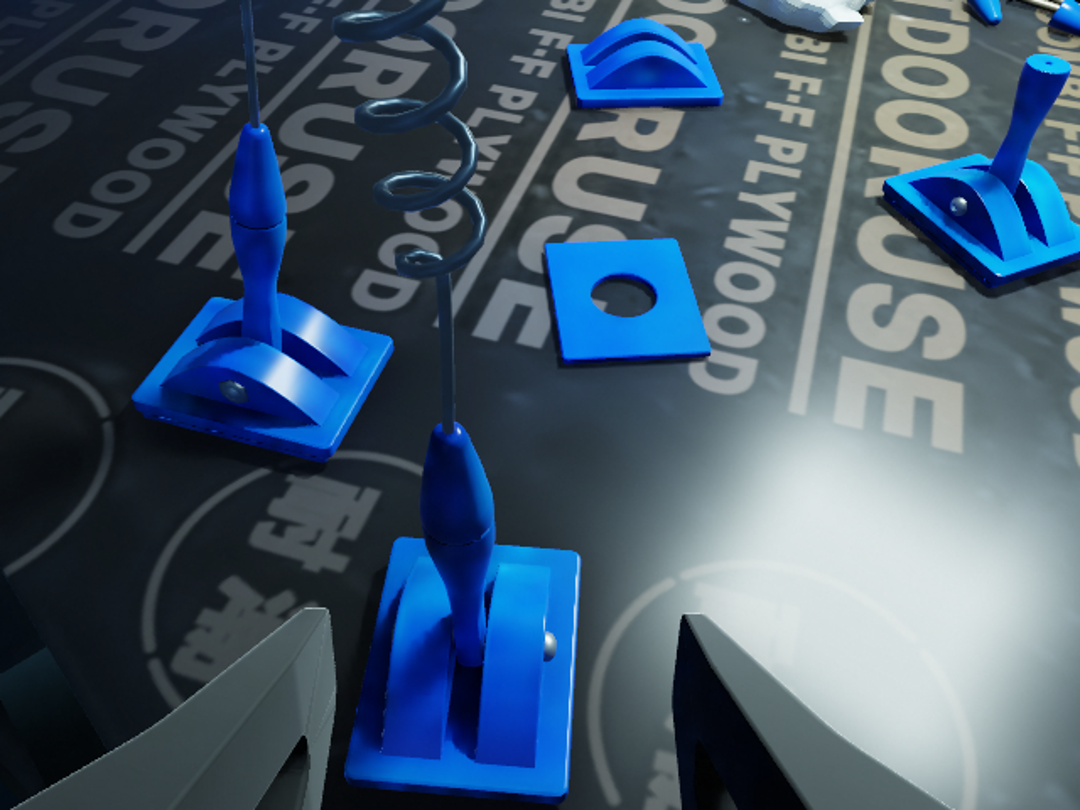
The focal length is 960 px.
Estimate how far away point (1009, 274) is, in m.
0.233
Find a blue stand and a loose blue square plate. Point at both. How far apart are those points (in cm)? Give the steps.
Blue stand: at (243, 394), depth ~ 19.1 cm
Loose blue square plate: at (599, 259), depth ~ 23.7 cm
Offset across the image ~ 8.1 cm
Depth offset = 23.7 - 19.1 = 4.6 cm
Total distance = sqrt(offset across the image**2 + depth offset**2) = sqrt(8.1**2 + 4.6**2) = 9.3 cm
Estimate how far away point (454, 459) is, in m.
0.116
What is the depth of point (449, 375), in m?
0.109
